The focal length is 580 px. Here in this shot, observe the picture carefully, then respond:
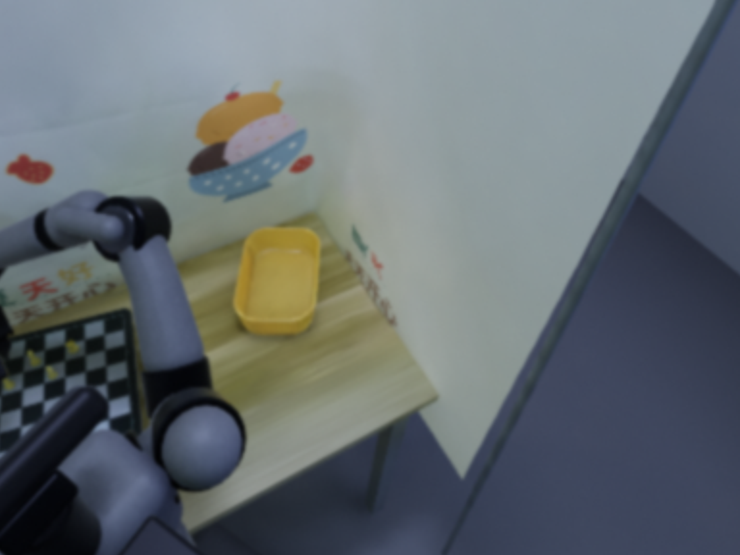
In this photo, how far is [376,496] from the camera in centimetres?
161.5

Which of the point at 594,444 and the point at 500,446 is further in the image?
the point at 594,444

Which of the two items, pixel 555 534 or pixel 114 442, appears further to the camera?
pixel 555 534

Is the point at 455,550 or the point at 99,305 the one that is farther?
the point at 455,550

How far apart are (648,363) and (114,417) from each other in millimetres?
1779

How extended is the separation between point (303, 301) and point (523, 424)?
39.99 inches

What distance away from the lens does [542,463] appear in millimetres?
1880

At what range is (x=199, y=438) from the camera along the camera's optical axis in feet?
1.924

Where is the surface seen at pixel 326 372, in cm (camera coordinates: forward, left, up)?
(117.4, 9.0, -18.1)

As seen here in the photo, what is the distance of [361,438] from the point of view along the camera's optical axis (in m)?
1.110

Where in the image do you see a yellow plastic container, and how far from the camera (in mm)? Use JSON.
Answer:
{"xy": [280, 264], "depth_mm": 1320}

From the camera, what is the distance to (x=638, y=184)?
560 mm

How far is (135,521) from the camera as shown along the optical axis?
578 millimetres

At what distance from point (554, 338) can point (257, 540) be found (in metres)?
1.230

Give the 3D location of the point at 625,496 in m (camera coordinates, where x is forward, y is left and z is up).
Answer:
(1.844, -0.749, -0.629)

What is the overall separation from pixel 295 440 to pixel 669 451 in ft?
4.540

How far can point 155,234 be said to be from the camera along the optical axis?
2.478ft

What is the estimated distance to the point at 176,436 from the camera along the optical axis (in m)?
0.591
